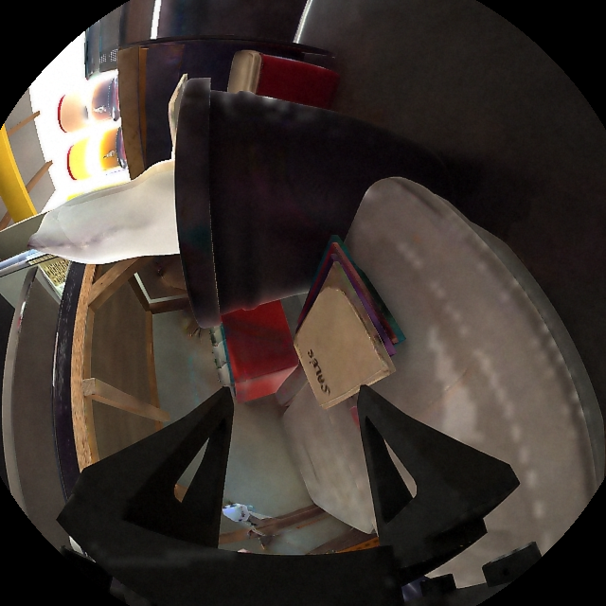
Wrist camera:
Would you say pixel 391,133 is behind the round black container at pixel 204,281, depth-wise, from the camera's view?
Yes
What's the 3D distance pixel 446,391 to the thin beige rectangular board at pixel 334,335, in cm? Leave out the unit.
13.9
Is the thin beige rectangular board at pixel 334,335 further back in the scene than the orange drink dispenser at pixel 110,145?
No
how far is the orange drink dispenser at pixel 110,145 from the teal notebook at pixel 379,300 in real life
Measure in cm. Leave out the unit.
153.8
